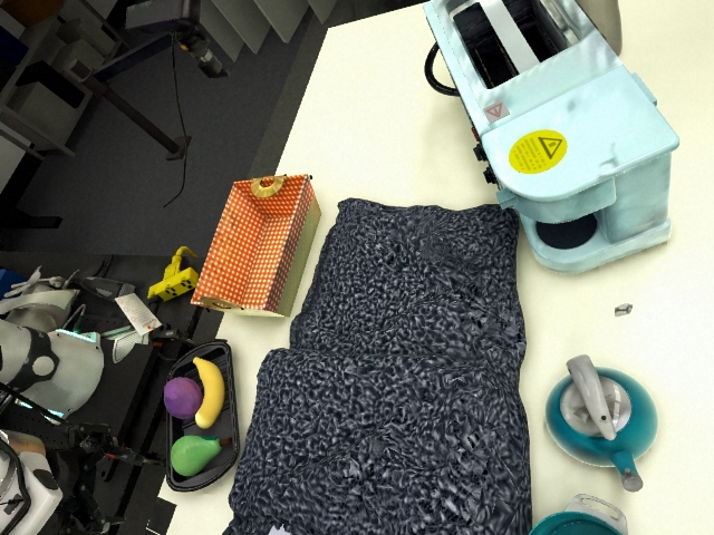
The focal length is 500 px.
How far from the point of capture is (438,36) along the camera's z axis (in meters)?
0.756

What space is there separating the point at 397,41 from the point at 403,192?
42.1 cm

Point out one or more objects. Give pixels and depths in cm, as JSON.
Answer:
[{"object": "light blue toaster", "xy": [577, 99], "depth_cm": 58.0}, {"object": "green toy pear", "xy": [191, 448], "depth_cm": 81.3}, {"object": "teal kettle", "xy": [637, 441], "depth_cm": 53.8}, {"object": "basket", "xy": [252, 231], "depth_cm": 102.3}, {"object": "toy banana", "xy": [215, 379], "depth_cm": 88.6}]

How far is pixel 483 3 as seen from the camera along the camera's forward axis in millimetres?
770

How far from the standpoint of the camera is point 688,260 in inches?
25.38

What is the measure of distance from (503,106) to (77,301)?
3.520ft

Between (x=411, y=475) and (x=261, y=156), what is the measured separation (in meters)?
2.126

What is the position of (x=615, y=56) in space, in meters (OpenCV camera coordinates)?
(0.303, -0.248, 0.587)

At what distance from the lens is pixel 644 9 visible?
2.792 ft

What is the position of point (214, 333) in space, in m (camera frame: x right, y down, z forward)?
(-0.594, 0.277, 2.090)

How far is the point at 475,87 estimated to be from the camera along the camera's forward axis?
675 millimetres

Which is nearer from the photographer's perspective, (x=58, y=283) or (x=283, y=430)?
(x=283, y=430)

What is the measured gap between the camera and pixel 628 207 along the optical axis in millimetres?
597

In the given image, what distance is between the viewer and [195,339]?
212.7 cm

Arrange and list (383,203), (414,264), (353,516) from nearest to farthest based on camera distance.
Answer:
(353,516)
(414,264)
(383,203)

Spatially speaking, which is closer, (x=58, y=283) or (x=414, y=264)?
(x=414, y=264)

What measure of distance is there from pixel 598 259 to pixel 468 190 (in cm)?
25.7

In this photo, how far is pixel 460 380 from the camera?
62.5 centimetres
